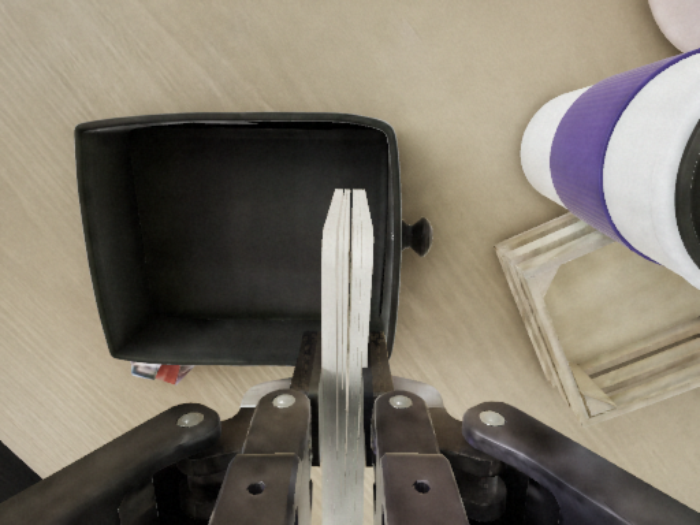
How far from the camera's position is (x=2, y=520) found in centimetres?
7.2

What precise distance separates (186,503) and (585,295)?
0.294m

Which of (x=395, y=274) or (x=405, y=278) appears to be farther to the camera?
(x=405, y=278)

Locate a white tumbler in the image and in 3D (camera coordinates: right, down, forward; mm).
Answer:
(591, 151), at (98, -45, 189)

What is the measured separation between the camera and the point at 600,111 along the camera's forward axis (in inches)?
7.51

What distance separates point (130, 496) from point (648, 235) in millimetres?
170

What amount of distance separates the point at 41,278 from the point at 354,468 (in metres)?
0.295

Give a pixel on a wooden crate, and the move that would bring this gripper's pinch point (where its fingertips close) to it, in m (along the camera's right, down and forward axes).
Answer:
[566,259], offset (0.119, -0.034, 0.104)

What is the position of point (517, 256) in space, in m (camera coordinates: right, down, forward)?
(0.099, -0.004, 0.276)

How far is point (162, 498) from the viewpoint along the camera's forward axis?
0.101m

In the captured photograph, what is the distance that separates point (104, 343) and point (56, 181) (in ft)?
0.388

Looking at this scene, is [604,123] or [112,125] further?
[112,125]

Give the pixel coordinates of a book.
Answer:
(337,454)

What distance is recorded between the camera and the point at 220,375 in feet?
1.129

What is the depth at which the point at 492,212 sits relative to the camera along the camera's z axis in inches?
12.07

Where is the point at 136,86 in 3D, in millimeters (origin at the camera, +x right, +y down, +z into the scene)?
(-133, -109, 289)

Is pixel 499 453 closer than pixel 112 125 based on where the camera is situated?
Yes

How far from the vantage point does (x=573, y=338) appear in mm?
324

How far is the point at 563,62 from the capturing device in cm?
28.0

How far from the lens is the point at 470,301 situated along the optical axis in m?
0.324
